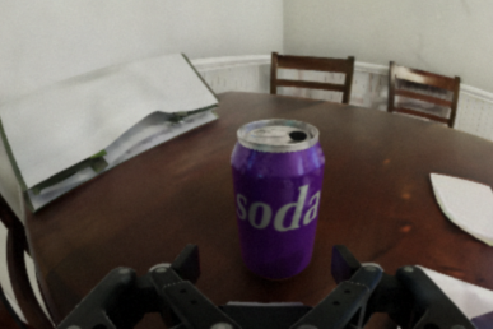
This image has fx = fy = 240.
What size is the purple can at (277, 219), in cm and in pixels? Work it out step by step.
True span ≈ 12.9 cm
Opposite edges: (277, 118), (277, 280)
Apparent span = 280 - 118 = 162 px
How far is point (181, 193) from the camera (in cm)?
32.2
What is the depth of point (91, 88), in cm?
40.7
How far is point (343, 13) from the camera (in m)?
1.16
